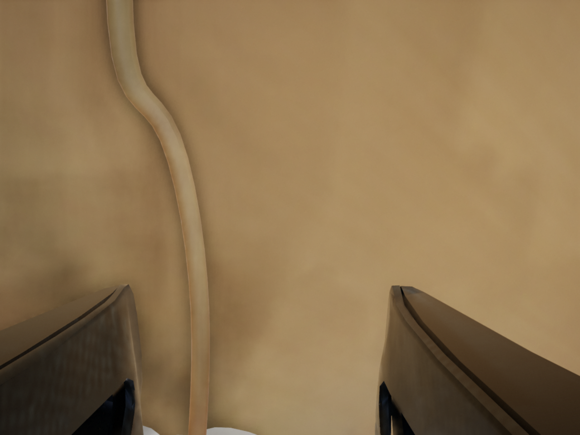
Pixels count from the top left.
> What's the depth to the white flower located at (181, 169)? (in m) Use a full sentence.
Relative to the camera, the white flower located at (181, 169) sits at a depth of 0.085 meters.
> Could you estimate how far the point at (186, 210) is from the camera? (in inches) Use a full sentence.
The z-distance from the camera to the point at (186, 210) is 3.4 inches.
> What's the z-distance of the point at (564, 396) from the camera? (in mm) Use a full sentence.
The point at (564, 396) appears at a camera distance of 41 millimeters.
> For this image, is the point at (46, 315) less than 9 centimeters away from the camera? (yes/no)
Yes
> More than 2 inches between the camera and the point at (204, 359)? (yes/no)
Yes
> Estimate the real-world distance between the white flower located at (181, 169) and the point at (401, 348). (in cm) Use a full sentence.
Measured point to point, the white flower located at (181, 169) and the point at (401, 348) are 3.9 centimeters apart.
